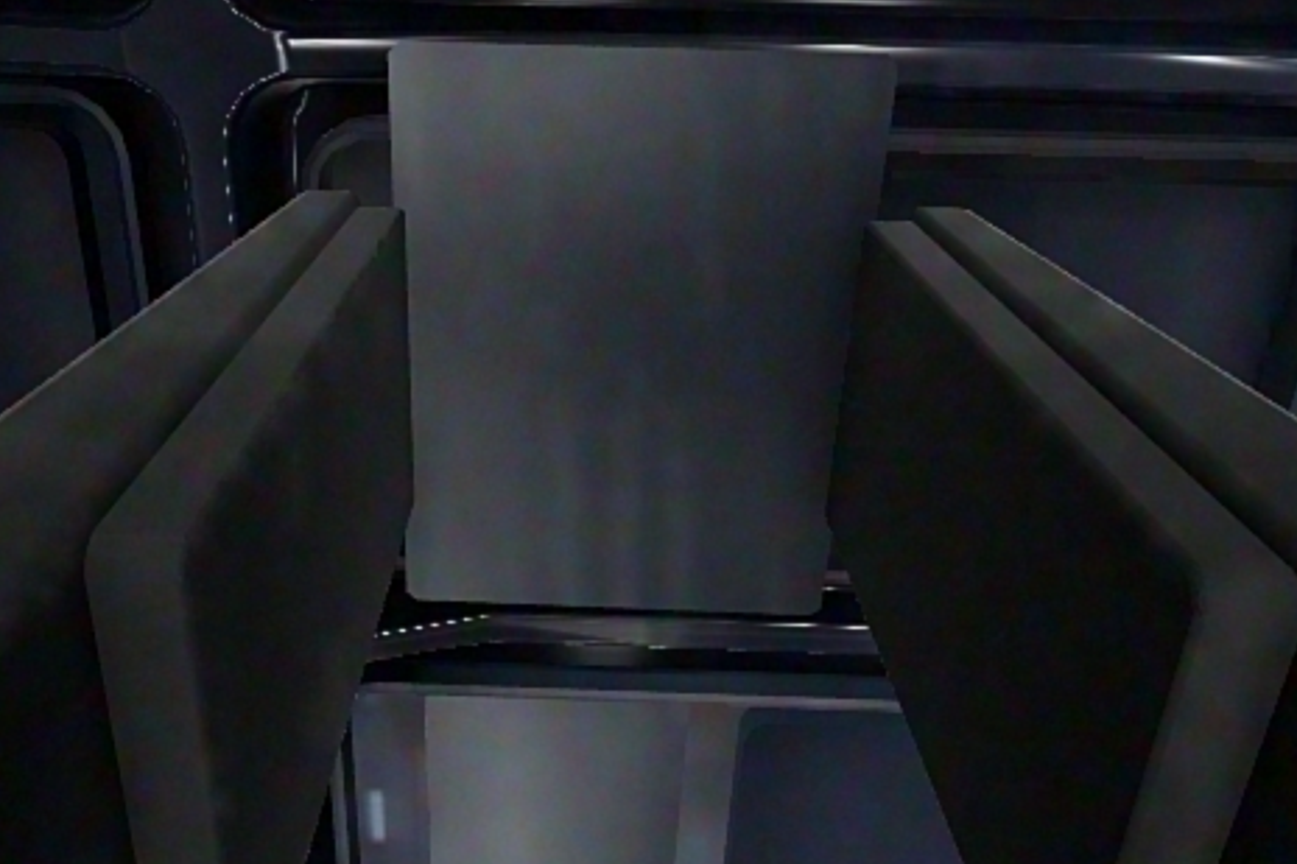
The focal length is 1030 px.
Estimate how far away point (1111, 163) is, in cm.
9.8
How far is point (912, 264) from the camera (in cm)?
5.8
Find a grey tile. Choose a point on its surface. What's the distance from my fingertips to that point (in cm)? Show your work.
Where the fingertips would meet: pixel (625, 367), depth ~ 7.2 cm
Grey tile: pixel (691, 272), depth ~ 6.8 cm
Ahead = object depth - fingertip depth = 6.8 - 7.2 = -0.4 cm
Right of the fingertips ~ 0.4 cm
Down from the fingertips ~ -0.6 cm
Straight-line distance = sqrt(ahead**2 + right**2 + down**2) = sqrt((-0.4)**2 + 0.4**2 + (-0.6)**2) = 0.8 cm
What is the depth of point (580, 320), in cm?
7.0
